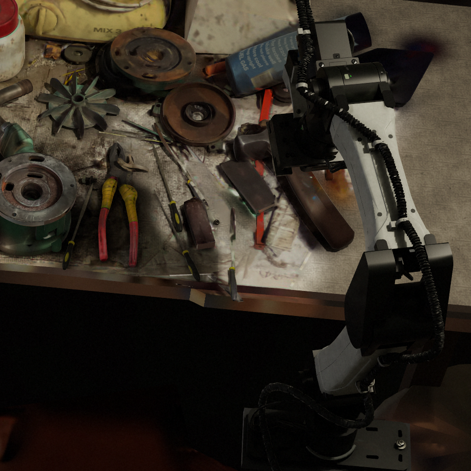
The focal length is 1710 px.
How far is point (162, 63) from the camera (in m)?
2.434
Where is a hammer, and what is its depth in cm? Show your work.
Pixel: (325, 221)
Endpoints: (308, 214), (330, 199)
Apparent size = sqrt((330 - 308)^2 + (214 - 199)^2) = 27 px
Actual size: about 3.7 cm
Depth = focal length * actual size / apparent size = 1710 * 3.7 / 27 = 234.3 cm
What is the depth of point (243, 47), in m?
2.511
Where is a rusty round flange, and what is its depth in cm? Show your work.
Pixel: (150, 52)
Endpoints: (110, 58), (196, 58)
Apparent size = 196 - 110 = 86 px
Actual size: about 12.4 cm
Depth = focal length * actual size / apparent size = 1710 * 12.4 / 86 = 246.6 cm
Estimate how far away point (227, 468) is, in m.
2.437
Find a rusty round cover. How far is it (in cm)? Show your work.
Pixel: (198, 134)
Endpoints: (162, 101), (233, 126)
Apparent size = sqrt((233 - 162)^2 + (126 - 101)^2) = 75 px
Actual size: about 10.8 cm
Depth = focal length * actual size / apparent size = 1710 * 10.8 / 75 = 246.2 cm
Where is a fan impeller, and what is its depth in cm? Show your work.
Pixel: (92, 110)
Endpoints: (37, 116), (115, 94)
Apparent size = sqrt((115 - 37)^2 + (116 - 94)^2) = 81 px
Actual size: about 11.8 cm
Depth = focal length * actual size / apparent size = 1710 * 11.8 / 81 = 249.1 cm
